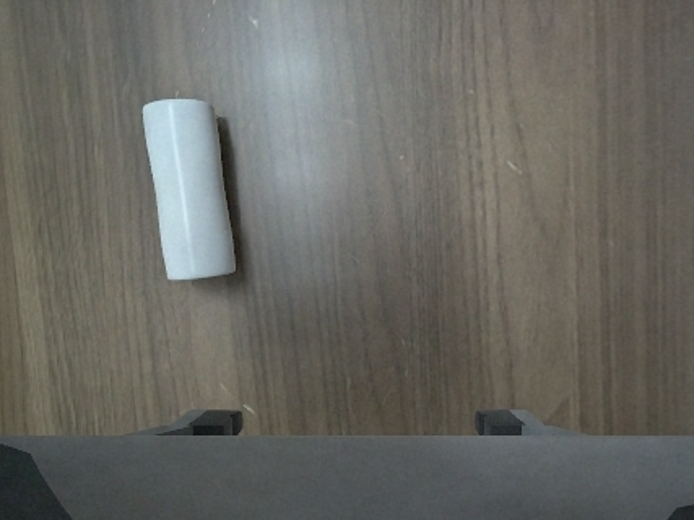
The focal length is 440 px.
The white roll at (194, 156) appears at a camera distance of 19.8cm.
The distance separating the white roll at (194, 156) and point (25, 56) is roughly 11.1cm.
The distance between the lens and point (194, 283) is 23.1cm.
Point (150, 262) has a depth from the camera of 23.2cm.
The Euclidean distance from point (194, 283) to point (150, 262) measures 2.5cm.
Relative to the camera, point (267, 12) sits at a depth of 21.5cm.
